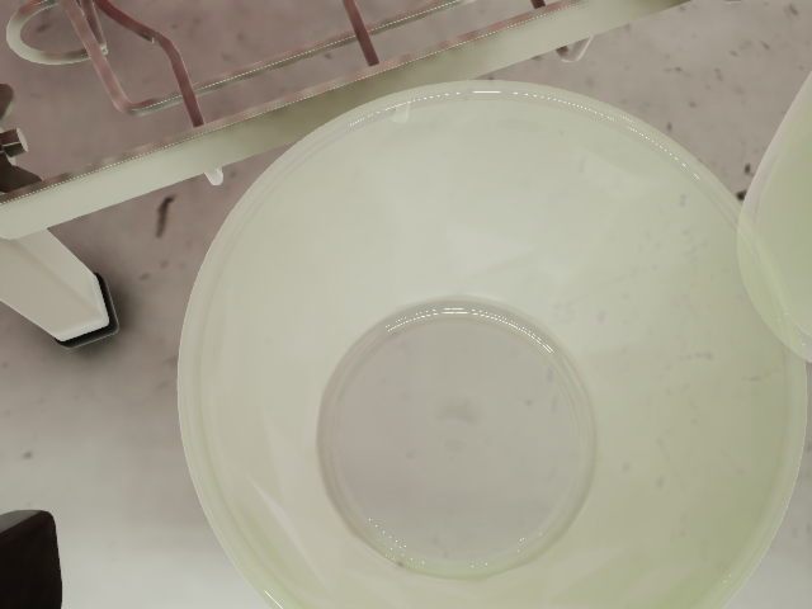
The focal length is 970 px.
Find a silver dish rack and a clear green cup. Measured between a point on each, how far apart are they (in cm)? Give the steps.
Silver dish rack: at (38, 284), depth ≈ 17.9 cm
Clear green cup: at (588, 293), depth ≈ 18.3 cm
Difference across the image ≈ 10.2 cm
Depth difference = 18.3 - 17.9 = 0.4 cm
Total distance = sqrt(difference across the image^2 + depth difference^2) = sqrt(10.2^2 + 0.4^2) = 10.2 cm
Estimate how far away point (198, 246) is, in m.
0.225
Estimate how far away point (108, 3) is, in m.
0.179
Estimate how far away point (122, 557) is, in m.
0.208
